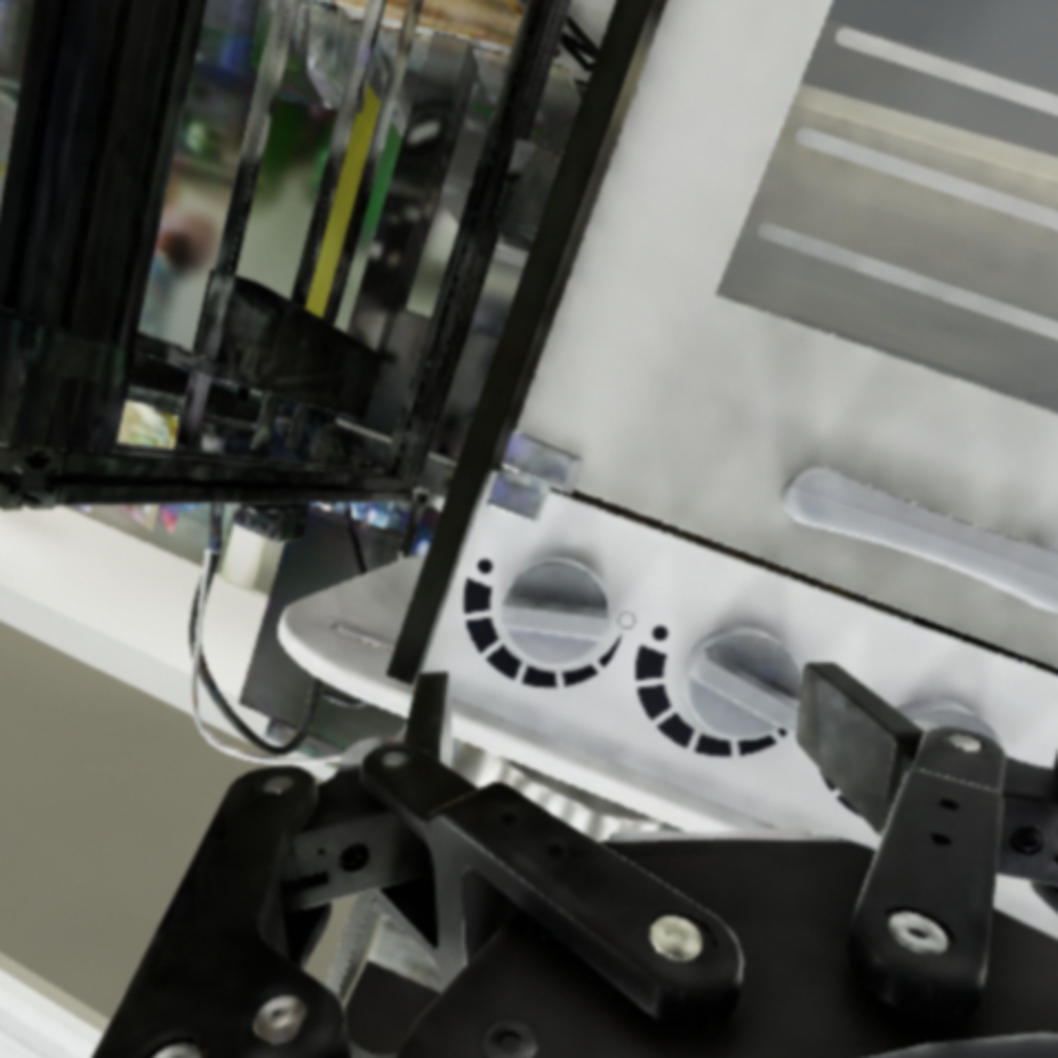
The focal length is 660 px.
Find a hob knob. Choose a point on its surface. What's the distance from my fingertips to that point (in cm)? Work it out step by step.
Where the fingertips would meet: at (619, 686), depth ≈ 17.0 cm
Hob knob: at (734, 663), depth ≈ 23.4 cm
Ahead = object depth - fingertip depth = 23.4 - 17.0 = 6.4 cm
Right of the fingertips ≈ 5.4 cm
Down from the fingertips ≈ 0.2 cm
Straight-line distance = sqrt(ahead^2 + right^2 + down^2) = sqrt(6.4^2 + 5.4^2 + 0.2^2) = 8.4 cm
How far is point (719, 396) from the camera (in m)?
0.24
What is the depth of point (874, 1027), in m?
0.07
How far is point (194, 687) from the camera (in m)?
0.51
